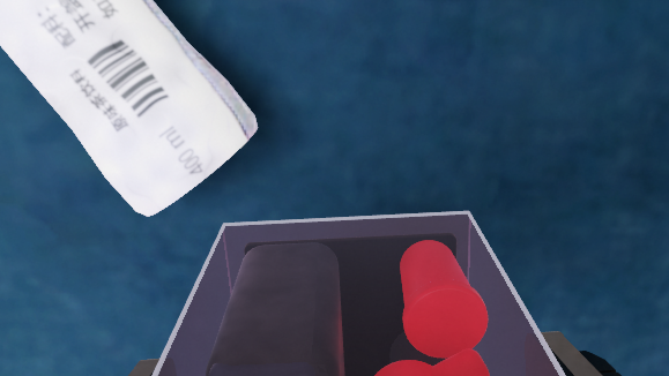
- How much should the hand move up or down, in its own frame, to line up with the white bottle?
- 7.2 cm up
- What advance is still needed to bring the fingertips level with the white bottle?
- 8.7 cm
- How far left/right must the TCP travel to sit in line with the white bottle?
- 7.7 cm to the left
